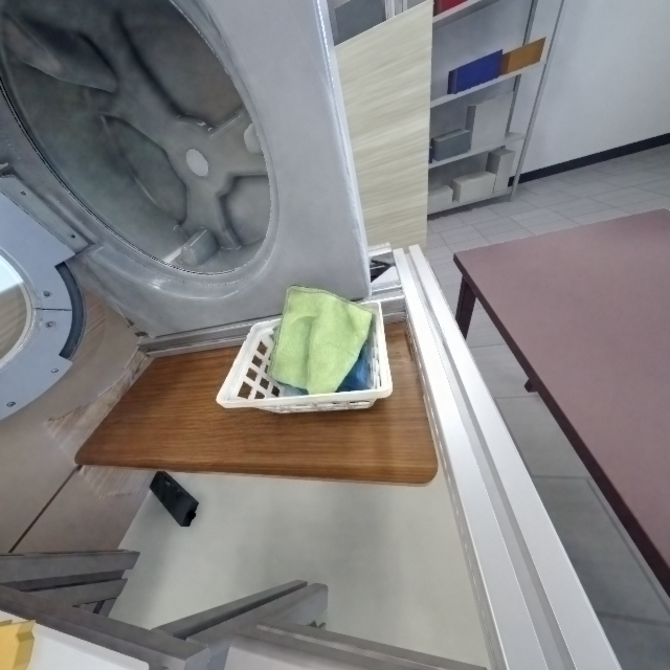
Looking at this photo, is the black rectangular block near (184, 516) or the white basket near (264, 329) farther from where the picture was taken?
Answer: the black rectangular block
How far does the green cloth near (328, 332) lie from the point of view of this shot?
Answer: 19.3 cm
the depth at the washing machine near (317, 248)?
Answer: 21.9 cm
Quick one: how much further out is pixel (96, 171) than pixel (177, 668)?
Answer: 16.5 cm
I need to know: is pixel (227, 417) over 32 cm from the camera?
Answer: no
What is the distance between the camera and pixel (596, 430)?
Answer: 24.5 cm
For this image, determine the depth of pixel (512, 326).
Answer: 36.8 cm
